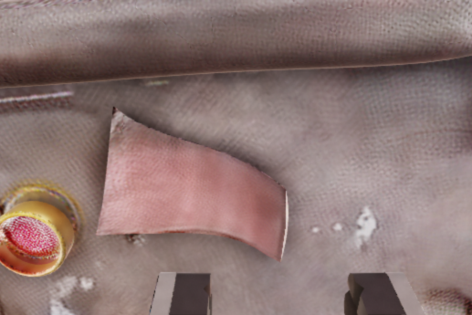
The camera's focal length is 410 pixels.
The alignment correction needed for the surface at column 5, row 24 in the gripper's frame is 86mm to the left and 67mm up.
Of the small yellow bottle cap at column 23, row 237 and the surface at column 159, row 223, the one the claw is nearest to is the surface at column 159, row 223.
The straight-line distance between the gripper tips and the surface at column 35, row 237 is 121mm.
The fingertips would draw level with the surface at column 5, row 24 after a forward move of 45mm.
